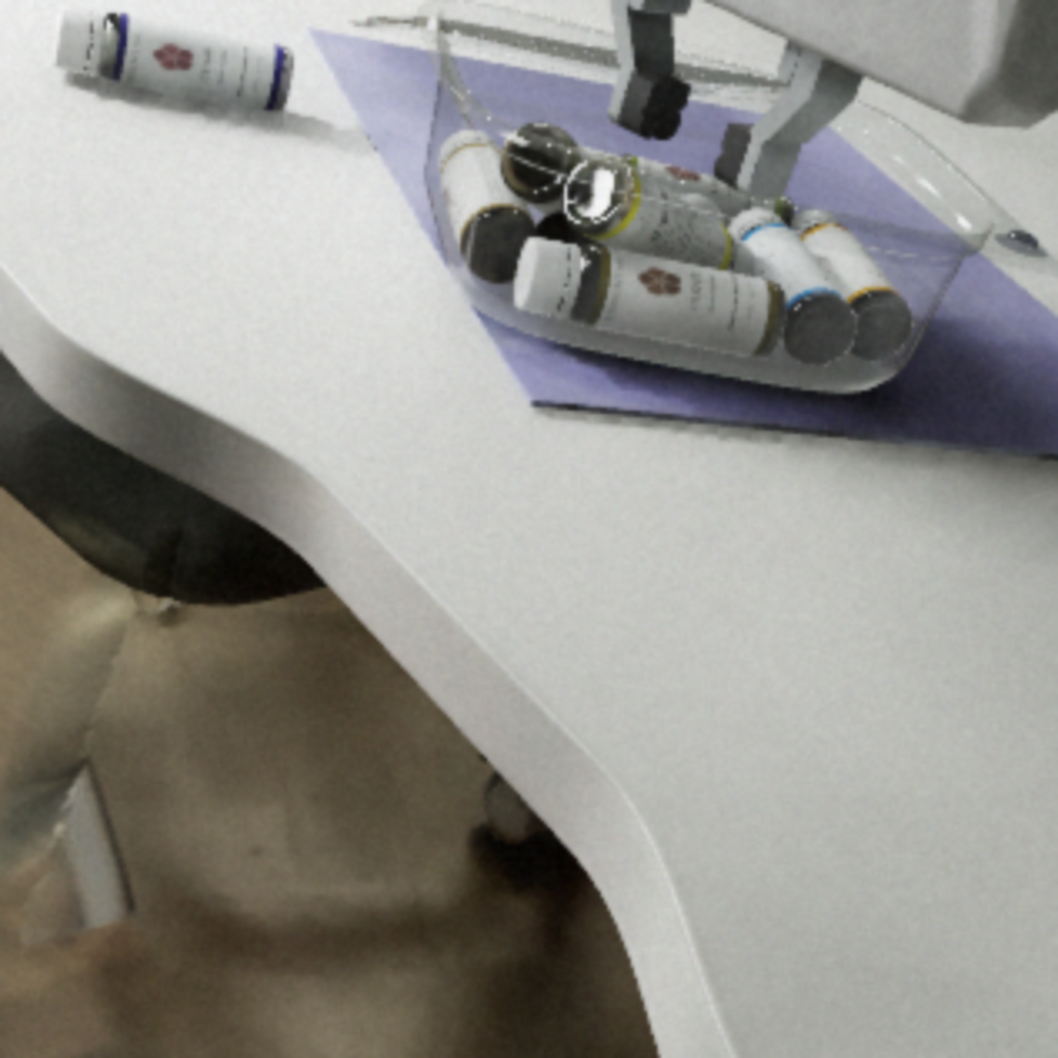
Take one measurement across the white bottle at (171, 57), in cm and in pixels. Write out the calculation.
True size ≈ 6.3 cm
Edges: (100, 44), (289, 81)
Size in the image = √((289 - 100)² + (81 - 44)²) = 193 px
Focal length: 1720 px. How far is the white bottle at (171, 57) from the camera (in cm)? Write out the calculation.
Distance from the camera = focal length · true size / size in the image = 1720 · 6.3 / 193 = 56.1 cm
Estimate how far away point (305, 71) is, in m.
0.67
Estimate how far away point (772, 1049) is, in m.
0.27
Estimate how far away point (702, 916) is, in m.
0.29
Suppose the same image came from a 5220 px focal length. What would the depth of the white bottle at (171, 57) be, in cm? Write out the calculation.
Distance from the camera = focal length · true size / size in the image = 5220 · 6.3 / 193 = 170.4 cm
